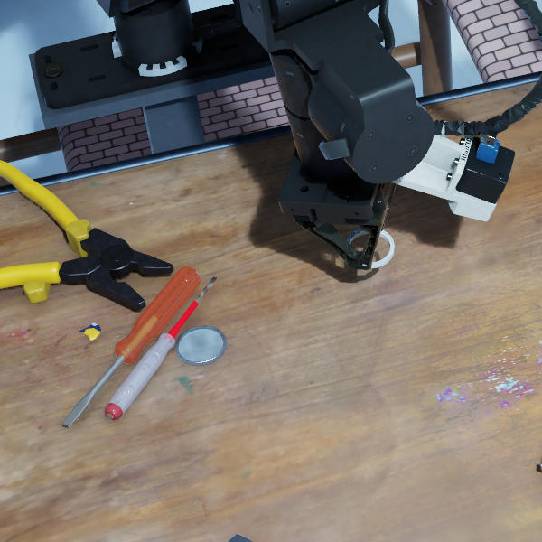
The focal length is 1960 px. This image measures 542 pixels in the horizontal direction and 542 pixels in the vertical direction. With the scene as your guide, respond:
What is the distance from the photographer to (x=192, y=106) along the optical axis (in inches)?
64.16

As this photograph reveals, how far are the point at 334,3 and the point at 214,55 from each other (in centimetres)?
40.6

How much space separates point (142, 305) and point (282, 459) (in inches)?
6.69

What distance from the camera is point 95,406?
1.39 m

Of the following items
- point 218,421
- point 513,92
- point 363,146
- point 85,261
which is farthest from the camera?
point 513,92

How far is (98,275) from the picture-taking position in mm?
1447

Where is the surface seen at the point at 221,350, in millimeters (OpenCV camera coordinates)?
(-35, 57, 1406)

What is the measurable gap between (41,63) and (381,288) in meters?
0.37

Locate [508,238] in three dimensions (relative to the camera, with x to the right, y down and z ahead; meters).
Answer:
(0.176, -0.024, 1.455)

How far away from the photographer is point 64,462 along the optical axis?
1356 millimetres

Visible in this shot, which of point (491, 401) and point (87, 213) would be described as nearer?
point (491, 401)

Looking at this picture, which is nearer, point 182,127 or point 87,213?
point 87,213

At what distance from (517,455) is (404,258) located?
20.2cm

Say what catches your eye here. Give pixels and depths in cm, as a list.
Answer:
- orange handled screwdriver (181, 283): 143.4 cm
- yellow handled pliers (95, 253): 146.7 cm
- grey round disc (203, 352): 140.9 cm

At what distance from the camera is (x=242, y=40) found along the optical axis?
160.2 centimetres

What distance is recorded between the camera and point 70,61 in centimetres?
160.7

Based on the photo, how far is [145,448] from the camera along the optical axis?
4.451 feet

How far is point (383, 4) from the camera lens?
1208 mm
